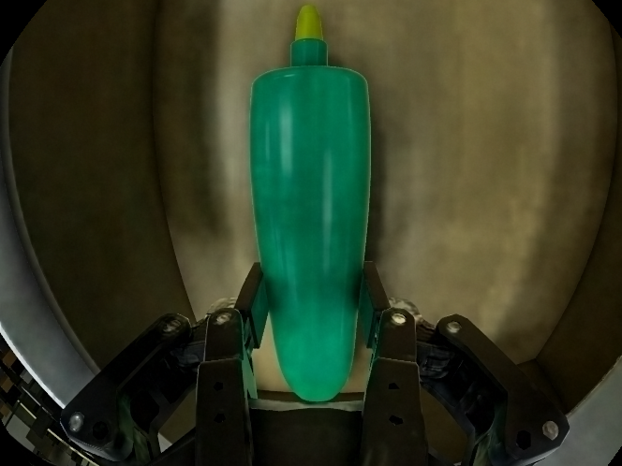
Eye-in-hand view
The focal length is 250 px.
deeper object, the green plastic bottle at (x=291, y=203) vs point (x=289, y=380):
point (x=289, y=380)
point (x=519, y=110) z-depth:
3.6 inches
true distance point (x=556, y=157) to the green plastic bottle at (x=291, y=203):
6.5 inches
